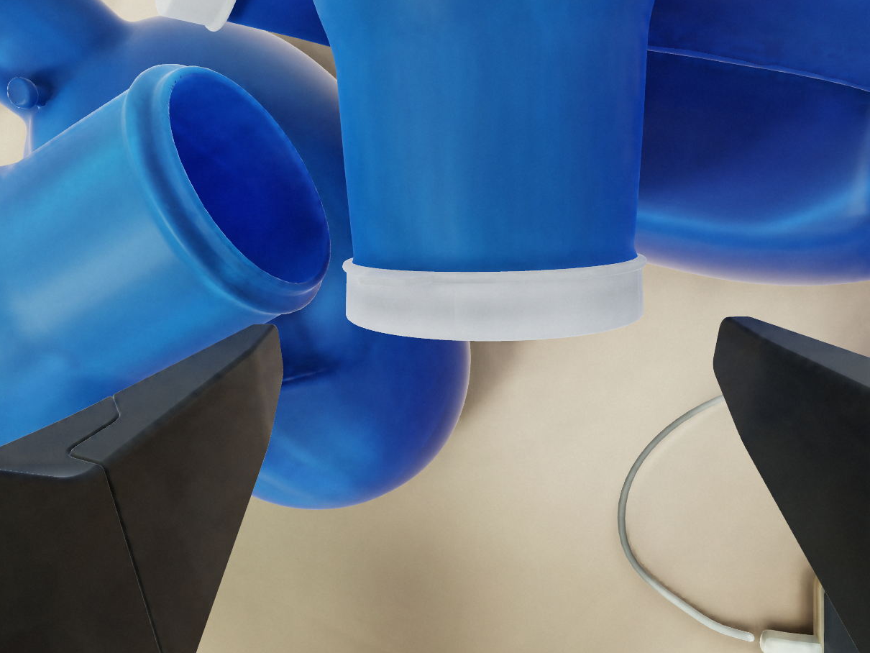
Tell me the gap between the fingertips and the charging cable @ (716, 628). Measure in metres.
0.254 m
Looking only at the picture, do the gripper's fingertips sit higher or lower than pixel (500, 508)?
Higher
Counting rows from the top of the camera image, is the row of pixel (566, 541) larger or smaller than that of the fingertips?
Larger
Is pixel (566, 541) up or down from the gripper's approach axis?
Down
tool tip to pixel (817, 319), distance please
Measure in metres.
0.210 m
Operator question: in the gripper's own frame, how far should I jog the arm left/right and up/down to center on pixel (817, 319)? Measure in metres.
Right by 0.146 m, down by 0.060 m
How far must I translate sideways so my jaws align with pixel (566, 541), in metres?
Right by 0.056 m
